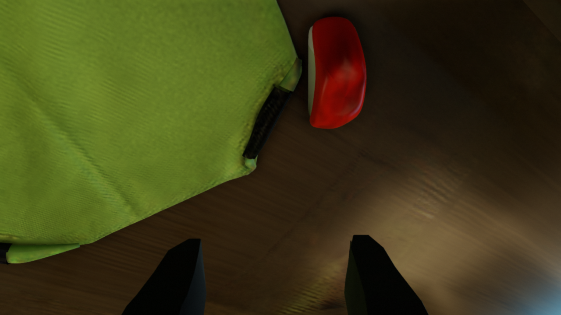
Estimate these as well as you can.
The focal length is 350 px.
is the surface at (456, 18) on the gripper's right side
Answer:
yes
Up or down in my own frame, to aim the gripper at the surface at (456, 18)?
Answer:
up
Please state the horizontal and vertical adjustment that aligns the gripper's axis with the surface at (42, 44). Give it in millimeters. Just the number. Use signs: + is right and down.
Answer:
[-118, -57]
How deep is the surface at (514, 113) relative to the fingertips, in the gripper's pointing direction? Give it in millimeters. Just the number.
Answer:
140
